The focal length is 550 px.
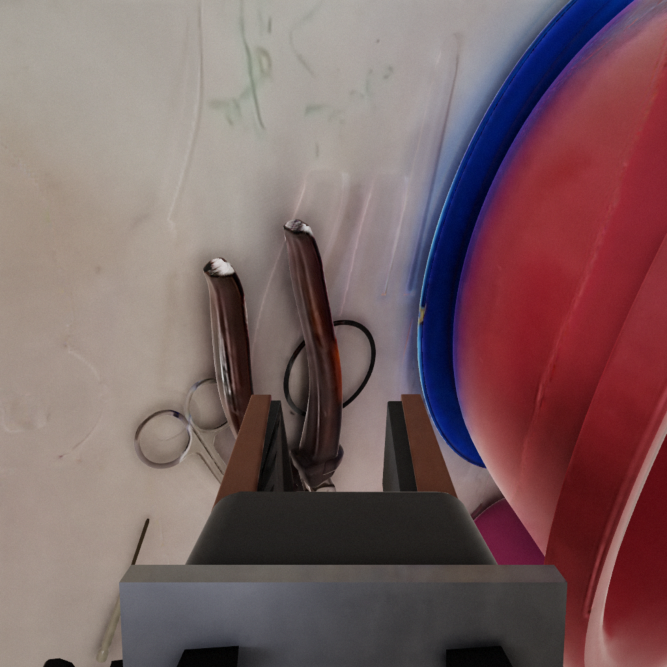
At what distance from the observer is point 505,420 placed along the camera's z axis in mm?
192

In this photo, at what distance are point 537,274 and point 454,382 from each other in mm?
126

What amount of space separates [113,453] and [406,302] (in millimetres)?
134

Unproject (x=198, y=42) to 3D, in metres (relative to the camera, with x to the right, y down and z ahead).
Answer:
(-0.038, -0.082, 0.154)

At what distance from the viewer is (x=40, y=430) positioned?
0.577ft

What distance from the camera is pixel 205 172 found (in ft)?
0.559

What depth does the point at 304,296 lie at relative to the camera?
7.38 inches

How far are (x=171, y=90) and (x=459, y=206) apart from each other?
12.7cm

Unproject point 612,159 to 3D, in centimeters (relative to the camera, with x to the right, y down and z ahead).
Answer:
(7.7, -4.8, 15.0)

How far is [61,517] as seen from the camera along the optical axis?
194mm

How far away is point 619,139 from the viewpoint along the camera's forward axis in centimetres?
15.1

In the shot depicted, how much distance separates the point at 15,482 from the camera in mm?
179

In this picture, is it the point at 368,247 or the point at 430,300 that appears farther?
the point at 430,300

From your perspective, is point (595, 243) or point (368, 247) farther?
point (368, 247)

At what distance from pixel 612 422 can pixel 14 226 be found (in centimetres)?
15.7

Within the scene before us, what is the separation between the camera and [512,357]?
18.2 cm

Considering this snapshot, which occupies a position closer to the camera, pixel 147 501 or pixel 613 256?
pixel 613 256

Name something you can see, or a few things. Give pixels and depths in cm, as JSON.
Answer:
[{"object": "brown handled pliers", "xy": [312, 457], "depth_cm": 23.0}, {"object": "thin black ring", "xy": [344, 321], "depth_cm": 22.6}, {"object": "small steel scissors", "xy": [208, 442], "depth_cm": 21.2}]
